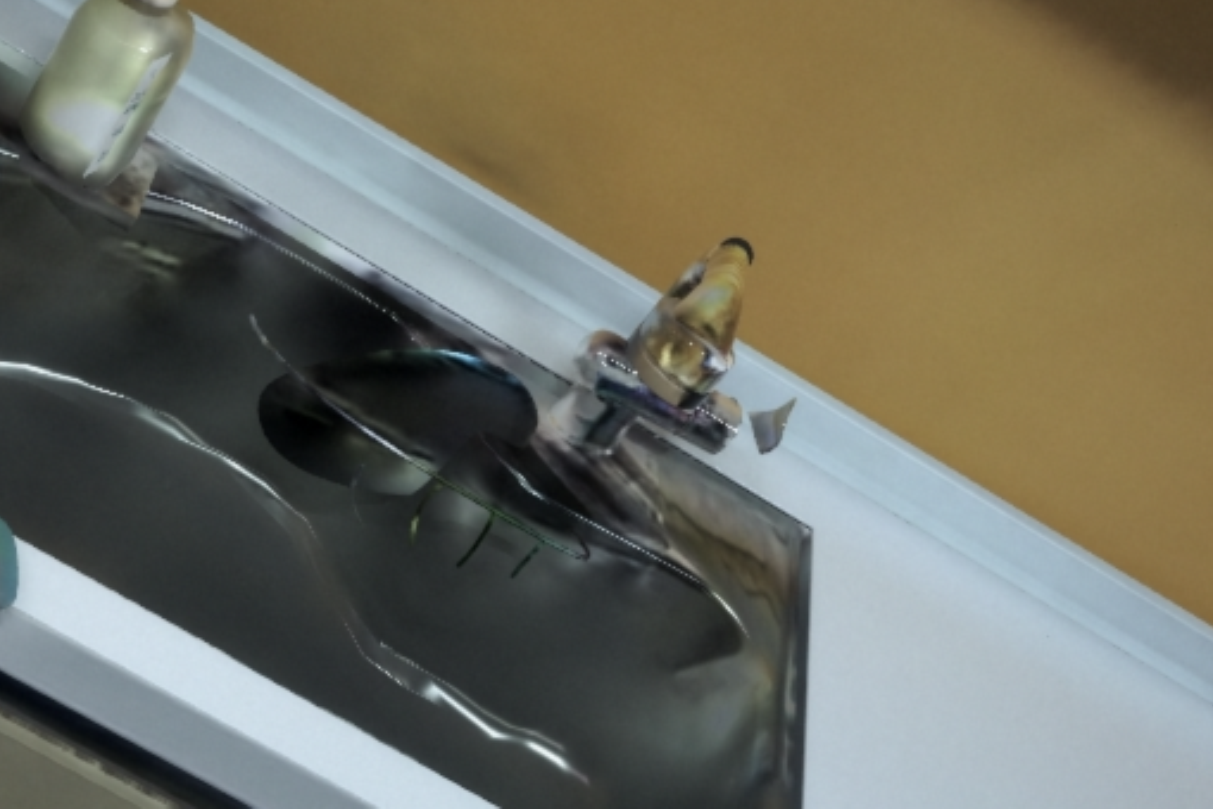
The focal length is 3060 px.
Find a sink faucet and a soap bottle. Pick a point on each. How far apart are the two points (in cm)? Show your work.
Sink faucet: pixel (600, 405), depth ~ 215.5 cm
Soap bottle: pixel (134, 55), depth ~ 200.4 cm
Difference across the image ~ 39.0 cm
Depth difference = 215.5 - 200.4 = 15.1 cm
Straight-line distance = sqrt(difference across the image**2 + depth difference**2) = sqrt(39.0**2 + 15.1**2) = 41.8 cm
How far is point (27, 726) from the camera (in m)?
1.779
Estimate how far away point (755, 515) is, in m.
2.243
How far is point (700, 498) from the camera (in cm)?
221.8
